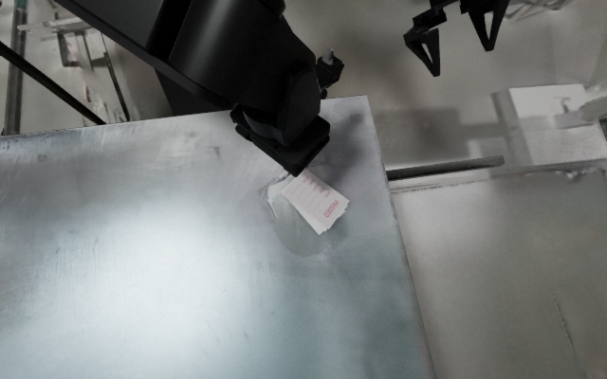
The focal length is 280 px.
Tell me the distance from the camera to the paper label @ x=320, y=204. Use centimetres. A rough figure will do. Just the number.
44
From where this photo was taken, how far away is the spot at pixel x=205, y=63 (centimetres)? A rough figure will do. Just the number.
16
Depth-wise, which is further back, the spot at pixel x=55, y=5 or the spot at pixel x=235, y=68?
spot at pixel x=55, y=5
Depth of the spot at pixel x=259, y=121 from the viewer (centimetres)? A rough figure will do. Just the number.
26
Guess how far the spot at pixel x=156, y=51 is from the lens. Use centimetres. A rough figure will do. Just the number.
17
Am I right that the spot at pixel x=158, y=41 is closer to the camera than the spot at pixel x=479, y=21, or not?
yes
